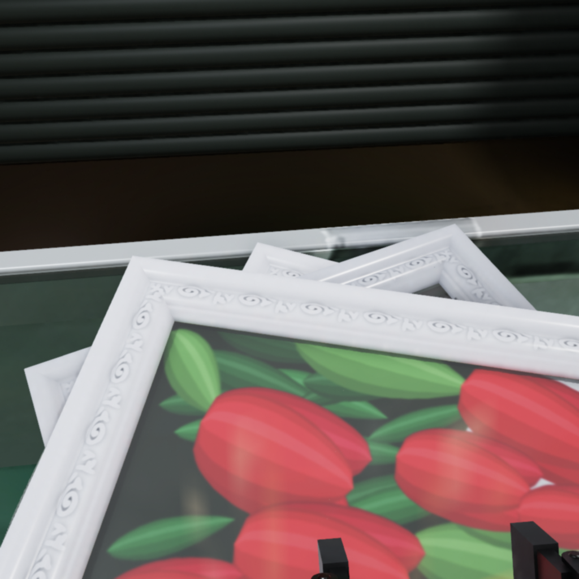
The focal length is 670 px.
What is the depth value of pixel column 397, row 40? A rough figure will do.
2.0 meters.
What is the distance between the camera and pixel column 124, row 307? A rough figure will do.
0.3 meters.
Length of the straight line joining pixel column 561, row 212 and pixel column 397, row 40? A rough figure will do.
1.7 meters.
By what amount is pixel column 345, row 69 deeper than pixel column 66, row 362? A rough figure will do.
1.7 meters.
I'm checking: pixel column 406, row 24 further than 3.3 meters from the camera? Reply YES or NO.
NO.
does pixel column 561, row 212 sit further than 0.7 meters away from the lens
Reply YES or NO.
NO.
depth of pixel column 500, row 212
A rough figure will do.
2.1 meters.
